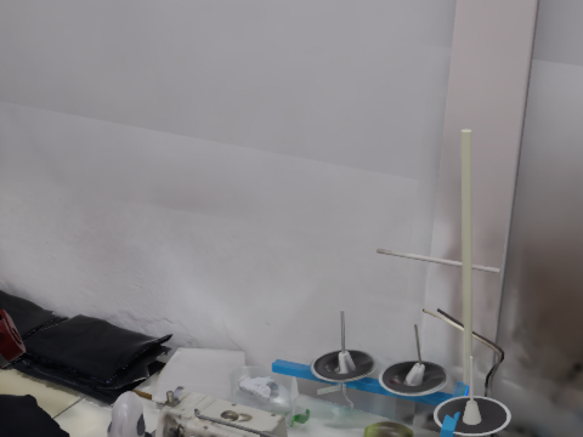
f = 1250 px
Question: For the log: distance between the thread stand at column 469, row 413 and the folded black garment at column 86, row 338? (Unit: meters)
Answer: Taking depth into account, the thread stand at column 469, row 413 and the folded black garment at column 86, row 338 are 0.83 m apart.

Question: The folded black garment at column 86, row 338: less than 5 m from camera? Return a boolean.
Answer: true

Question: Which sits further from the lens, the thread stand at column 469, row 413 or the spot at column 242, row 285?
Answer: Comparing how far the spot at column 242, row 285 and the thread stand at column 469, row 413 are from the camera, the farther is the spot at column 242, row 285.

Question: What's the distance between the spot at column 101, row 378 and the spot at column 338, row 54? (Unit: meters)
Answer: The estimated distance from the spot at column 338, row 54 to the spot at column 101, row 378 is 0.74 m.

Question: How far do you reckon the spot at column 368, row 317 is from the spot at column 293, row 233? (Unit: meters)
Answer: Measured in 3D, the distance from the spot at column 368, row 317 to the spot at column 293, row 233 is 0.21 m.

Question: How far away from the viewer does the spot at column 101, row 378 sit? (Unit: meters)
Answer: The z-distance from the camera to the spot at column 101, row 378 is 2.31 m.

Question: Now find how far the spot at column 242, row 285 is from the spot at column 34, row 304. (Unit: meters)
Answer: Straight-line distance, the spot at column 34, row 304 to the spot at column 242, row 285: 0.48 m.

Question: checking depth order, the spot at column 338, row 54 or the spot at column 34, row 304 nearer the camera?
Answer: In the comparison between the spot at column 338, row 54 and the spot at column 34, row 304, the closer to the camera is the spot at column 338, row 54.

